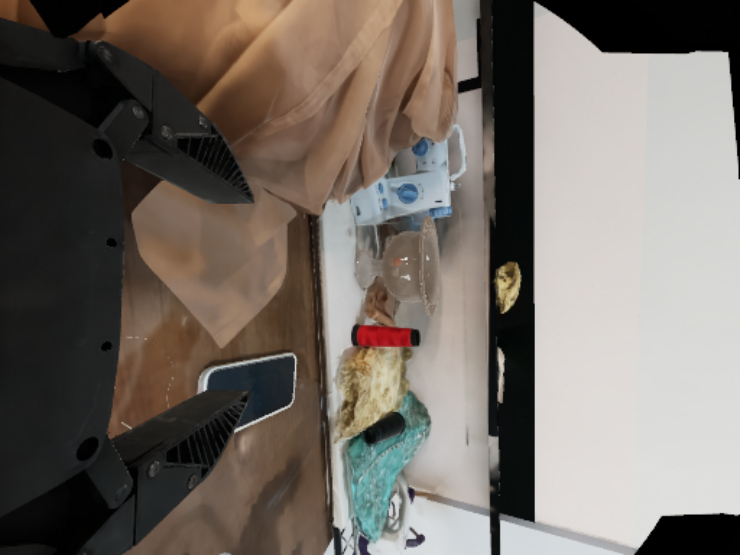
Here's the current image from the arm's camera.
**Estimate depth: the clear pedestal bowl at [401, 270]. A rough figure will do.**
Roughly 50 centimetres

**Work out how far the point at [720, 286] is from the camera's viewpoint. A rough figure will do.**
Roughly 56 centimetres

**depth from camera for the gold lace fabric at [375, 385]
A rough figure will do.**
Roughly 56 centimetres

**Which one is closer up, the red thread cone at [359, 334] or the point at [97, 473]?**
The point at [97, 473]

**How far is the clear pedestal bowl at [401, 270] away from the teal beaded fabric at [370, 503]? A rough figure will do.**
Roughly 44 centimetres

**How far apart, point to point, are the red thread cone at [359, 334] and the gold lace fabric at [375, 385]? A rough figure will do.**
Roughly 11 centimetres

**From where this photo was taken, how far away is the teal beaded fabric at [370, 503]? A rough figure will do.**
Roughly 53 centimetres

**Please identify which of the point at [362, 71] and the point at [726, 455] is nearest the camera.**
The point at [362, 71]

